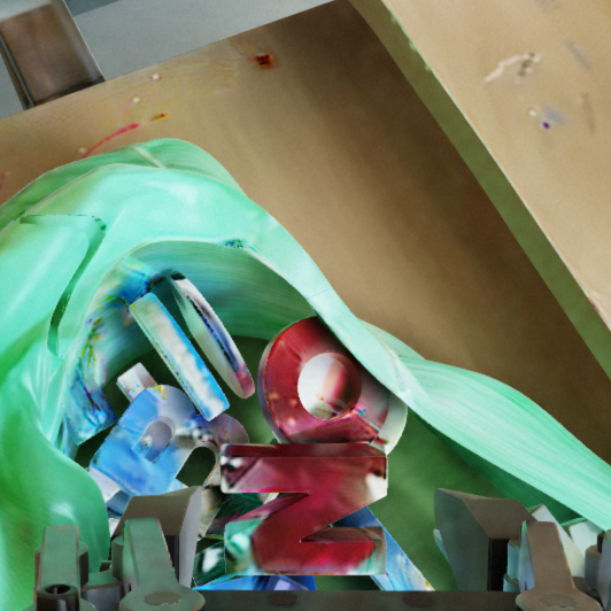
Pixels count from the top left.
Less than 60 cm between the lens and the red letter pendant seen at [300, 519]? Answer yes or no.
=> Yes.
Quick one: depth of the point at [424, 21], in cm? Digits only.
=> 31.0
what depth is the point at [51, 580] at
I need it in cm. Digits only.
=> 12.4
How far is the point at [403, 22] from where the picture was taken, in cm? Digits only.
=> 31.0
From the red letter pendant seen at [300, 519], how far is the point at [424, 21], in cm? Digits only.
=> 17.0
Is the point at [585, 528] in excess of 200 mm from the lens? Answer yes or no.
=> Yes.
